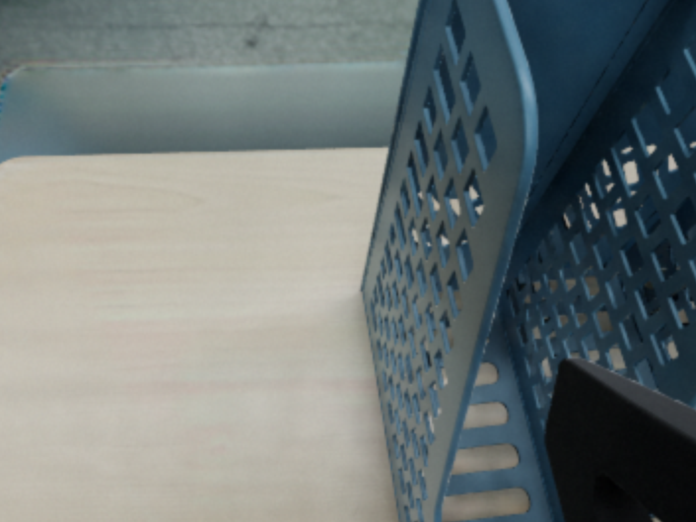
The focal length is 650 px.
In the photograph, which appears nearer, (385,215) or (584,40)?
(584,40)

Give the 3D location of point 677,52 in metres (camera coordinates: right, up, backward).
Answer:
(0.108, 0.069, -0.218)

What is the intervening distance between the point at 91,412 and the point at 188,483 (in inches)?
2.80

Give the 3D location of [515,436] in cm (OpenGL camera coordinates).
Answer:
(9.5, -10.0, -37.8)

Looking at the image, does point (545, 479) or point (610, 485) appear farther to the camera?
point (545, 479)

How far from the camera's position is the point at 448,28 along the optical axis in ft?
0.617

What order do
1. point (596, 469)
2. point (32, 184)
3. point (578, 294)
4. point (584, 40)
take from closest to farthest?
point (596, 469) → point (584, 40) → point (578, 294) → point (32, 184)

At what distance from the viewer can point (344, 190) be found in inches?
17.50

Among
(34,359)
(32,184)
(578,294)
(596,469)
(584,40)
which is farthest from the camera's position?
(32,184)

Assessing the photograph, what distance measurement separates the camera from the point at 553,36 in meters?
0.227

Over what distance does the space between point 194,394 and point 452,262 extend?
0.747 feet

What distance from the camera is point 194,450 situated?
1.198 feet

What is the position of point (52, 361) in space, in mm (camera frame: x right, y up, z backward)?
(-178, -61, -380)

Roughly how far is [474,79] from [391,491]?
9.12 inches

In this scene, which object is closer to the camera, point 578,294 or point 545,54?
point 545,54

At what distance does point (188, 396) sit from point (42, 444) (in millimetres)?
85

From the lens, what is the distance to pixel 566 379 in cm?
8.3

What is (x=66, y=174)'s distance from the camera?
1.429 feet

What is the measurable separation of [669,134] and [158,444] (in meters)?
0.297

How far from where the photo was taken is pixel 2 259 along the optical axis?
1.332 ft

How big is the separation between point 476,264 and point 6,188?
36.9 centimetres

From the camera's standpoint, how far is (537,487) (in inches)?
14.45

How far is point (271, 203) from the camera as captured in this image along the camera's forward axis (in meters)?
0.436
